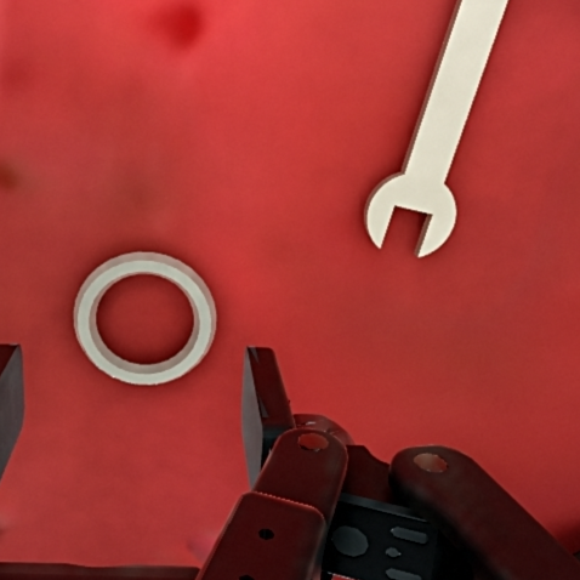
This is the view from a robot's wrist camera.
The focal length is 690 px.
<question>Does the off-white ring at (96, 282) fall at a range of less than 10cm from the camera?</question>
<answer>No</answer>
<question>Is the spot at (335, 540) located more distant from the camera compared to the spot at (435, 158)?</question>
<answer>No</answer>
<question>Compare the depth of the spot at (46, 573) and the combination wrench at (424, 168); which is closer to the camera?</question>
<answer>The spot at (46, 573)</answer>
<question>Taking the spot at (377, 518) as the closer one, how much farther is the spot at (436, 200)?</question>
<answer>About 7.8cm</answer>
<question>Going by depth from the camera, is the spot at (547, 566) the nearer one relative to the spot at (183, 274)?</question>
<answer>Yes</answer>
